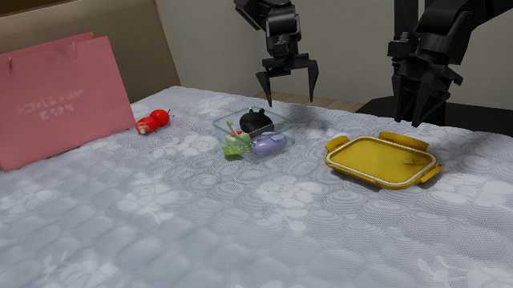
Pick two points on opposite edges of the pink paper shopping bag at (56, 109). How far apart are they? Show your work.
Real size: about 28.9 cm
Edges: (35, 45), (70, 149)
Size in the image = sqrt((70 - 35)^2 + (149 - 45)^2) = 110 px
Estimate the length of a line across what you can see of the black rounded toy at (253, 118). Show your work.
Real size: about 6.6 cm
Edges: (239, 125), (265, 114)
Size in the image = sqrt((265 - 239)^2 + (125 - 114)^2) = 28 px
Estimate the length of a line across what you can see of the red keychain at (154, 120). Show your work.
Real size: about 9.7 cm
Edges: (136, 129), (168, 114)
Size in the image = sqrt((168 - 136)^2 + (129 - 114)^2) = 35 px
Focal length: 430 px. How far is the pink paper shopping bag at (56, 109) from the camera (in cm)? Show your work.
Distance from the camera = focal length * real size / size in the image = 430 * 28.9 / 110 = 113.0 cm
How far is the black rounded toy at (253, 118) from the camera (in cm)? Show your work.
Distance from the camera = focal length * real size / size in the image = 430 * 6.6 / 28 = 101.4 cm
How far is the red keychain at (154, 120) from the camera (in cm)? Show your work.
Distance from the camera = focal length * real size / size in the image = 430 * 9.7 / 35 = 119.2 cm
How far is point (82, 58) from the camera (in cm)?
109.8
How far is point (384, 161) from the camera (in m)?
0.831
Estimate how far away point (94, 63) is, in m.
1.118
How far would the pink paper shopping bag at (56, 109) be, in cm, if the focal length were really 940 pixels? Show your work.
Distance from the camera = focal length * real size / size in the image = 940 * 28.9 / 110 = 247.0 cm
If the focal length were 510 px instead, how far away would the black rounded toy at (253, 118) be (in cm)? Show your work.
Distance from the camera = focal length * real size / size in the image = 510 * 6.6 / 28 = 120.2 cm
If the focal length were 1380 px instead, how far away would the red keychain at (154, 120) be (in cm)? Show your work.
Distance from the camera = focal length * real size / size in the image = 1380 * 9.7 / 35 = 382.5 cm
